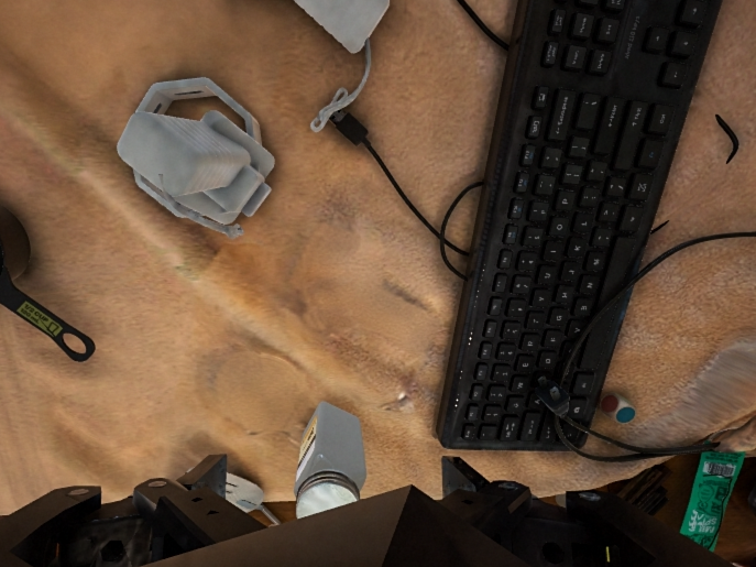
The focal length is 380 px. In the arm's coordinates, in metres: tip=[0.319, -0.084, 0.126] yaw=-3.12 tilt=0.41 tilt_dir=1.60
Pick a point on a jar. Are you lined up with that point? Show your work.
Jar: pixel (332, 439)
Going straight down, the gripper lands at: (332, 334)
Offset right in the picture ~ 0.000 m
Offset up in the picture ~ -0.066 m
Picture right, in the arm's axes = (cos(yaw), sin(yaw)) = (cos(-3.12), sin(-3.12)) = (-1.000, -0.022)
Picture up, in the arm's axes = (-sin(yaw), cos(yaw)) = (0.022, -1.000)
Move = offset right * picture right + offset up * picture up = 0.000 * (-1.000, -0.022) + (-0.066) * (0.022, -1.000) = (-0.001, 0.066) m
Target = tip + move = (0.319, -0.084) + (-0.001, 0.066) = (0.318, -0.018) m
Distance to move = sqrt((-0.001)**2 + 0.066**2) = 0.066 m
Lined up (within 0.02 m)? 0.066 >= 0.02, so no
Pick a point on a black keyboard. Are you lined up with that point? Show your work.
Black keyboard: pixel (567, 66)
Going straight down, the gripper lands at: (332, 334)
Offset right in the picture ~ 0.159 m
Offset up in the picture ~ 0.201 m
Picture right, in the arm's axes = (cos(yaw), sin(yaw)) = (cos(-3.12), sin(-3.12)) = (-1.000, -0.022)
Picture up, in the arm's axes = (-sin(yaw), cos(yaw)) = (0.022, -1.000)
Move = offset right * picture right + offset up * picture up = 0.159 * (-1.000, -0.022) + 0.201 * (0.022, -1.000) = (-0.155, -0.204) m
Target = tip + move = (0.319, -0.084) + (-0.155, -0.204) = (0.164, -0.288) m
Distance to move = sqrt((-0.155)**2 + (-0.204)**2) = 0.256 m
Lined up (within 0.02 m)? 0.256 >= 0.02, so no
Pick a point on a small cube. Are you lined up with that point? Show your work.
Small cube: pixel (612, 407)
Going straight down, the gripper lands at: (332, 334)
Offset right in the picture ~ 0.246 m
Offset up in the picture ~ -0.065 m
Picture right, in the arm's axes = (cos(yaw), sin(yaw)) = (cos(-3.12), sin(-3.12)) = (-1.000, -0.022)
Picture up, in the arm's axes = (-sin(yaw), cos(yaw)) = (0.022, -1.000)
Move = offset right * picture right + offset up * picture up = 0.246 * (-1.000, -0.022) + (-0.065) * (0.022, -1.000) = (-0.247, 0.060) m
Target = tip + move = (0.319, -0.084) + (-0.247, 0.060) = (0.072, -0.024) m
Distance to move = sqrt((-0.247)**2 + 0.060**2) = 0.254 m
Lined up (within 0.02 m)? 0.254 >= 0.02, so no
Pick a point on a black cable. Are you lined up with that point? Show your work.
Black cable: pixel (557, 404)
Going straight down, the gripper lands at: (332, 334)
Offset right in the picture ~ 0.177 m
Offset up in the picture ~ -0.044 m
Picture right, in the arm's axes = (cos(yaw), sin(yaw)) = (cos(-3.12), sin(-3.12)) = (-1.000, -0.022)
Picture up, in the arm's axes = (-sin(yaw), cos(yaw)) = (0.022, -1.000)
Move = offset right * picture right + offset up * picture up = 0.177 * (-1.000, -0.022) + (-0.044) * (0.022, -1.000) = (-0.178, 0.040) m
Target = tip + move = (0.319, -0.084) + (-0.178, 0.040) = (0.141, -0.044) m
Distance to move = sqrt((-0.178)**2 + 0.040**2) = 0.182 m
Lined up (within 0.02 m)? 0.182 >= 0.02, so no
